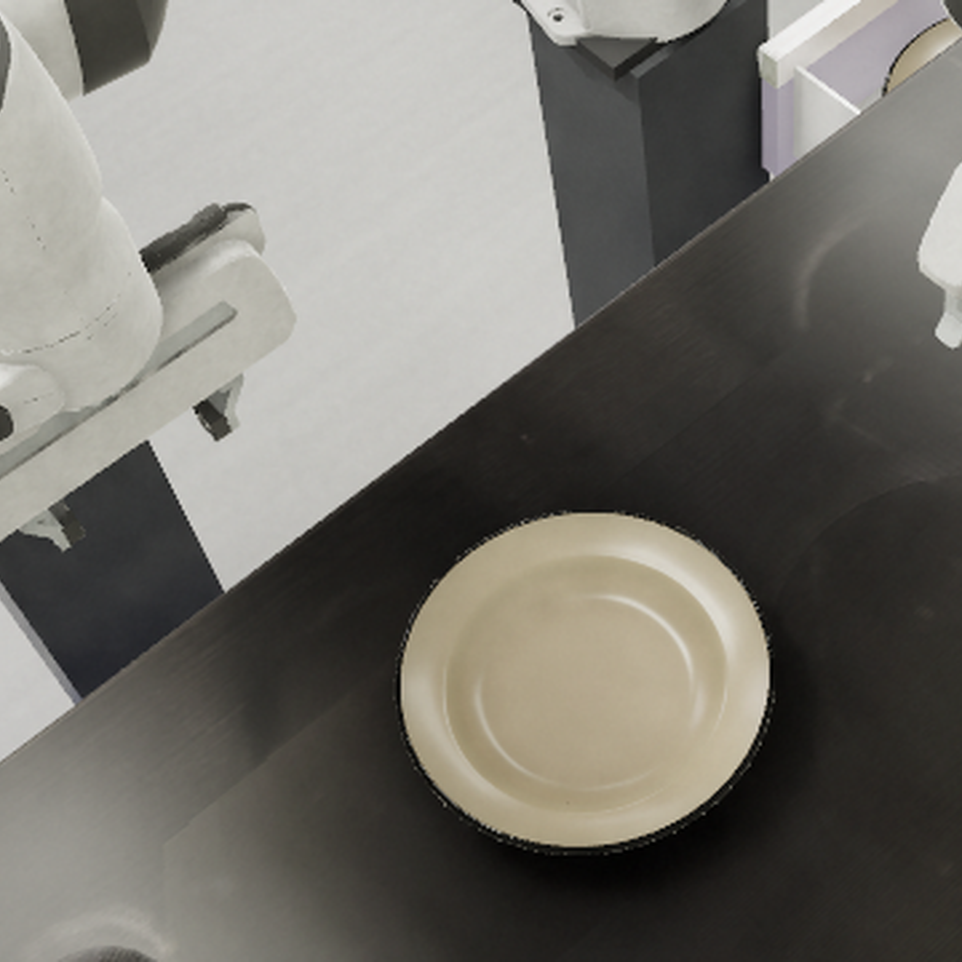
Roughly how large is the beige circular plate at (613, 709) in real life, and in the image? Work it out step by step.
Real span ≈ 22.8 cm
Opposite edges: (396, 682), (774, 682)
Span in the image = 774 - 396 = 378 px
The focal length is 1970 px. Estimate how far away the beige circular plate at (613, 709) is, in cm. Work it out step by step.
Depth = focal length · real span / span in the image = 1970 · 22.8 / 378 = 118.8 cm
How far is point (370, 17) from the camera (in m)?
2.64
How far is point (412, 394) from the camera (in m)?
2.30
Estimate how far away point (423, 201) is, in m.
2.46
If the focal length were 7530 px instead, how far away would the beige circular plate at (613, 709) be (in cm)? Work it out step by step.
Depth = focal length · real span / span in the image = 7530 · 22.8 / 378 = 454.2 cm
